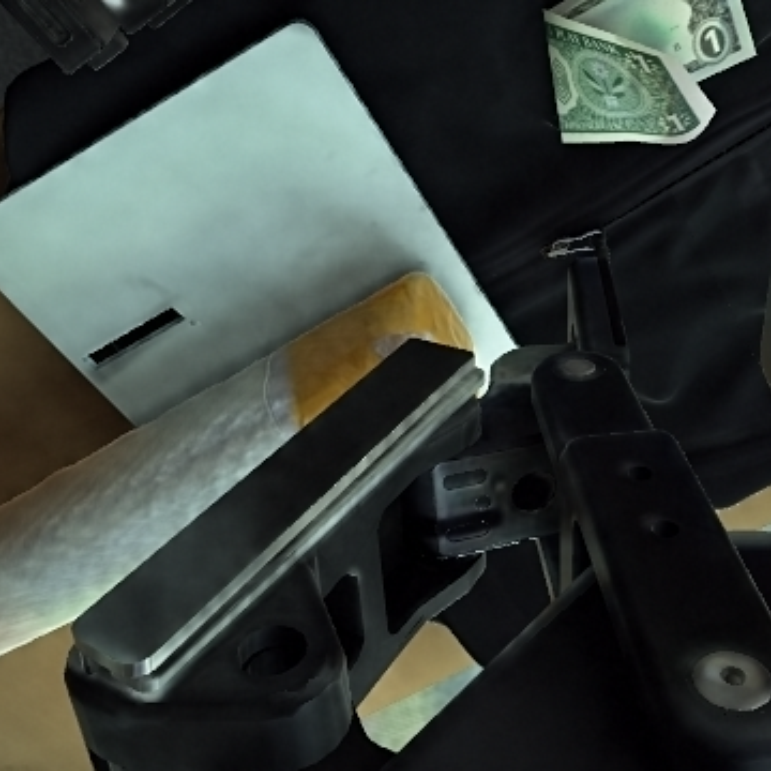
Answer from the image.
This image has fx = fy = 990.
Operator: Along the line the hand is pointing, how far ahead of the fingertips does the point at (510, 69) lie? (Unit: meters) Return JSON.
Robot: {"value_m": 0.294}
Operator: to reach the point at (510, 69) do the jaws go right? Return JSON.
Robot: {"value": false}
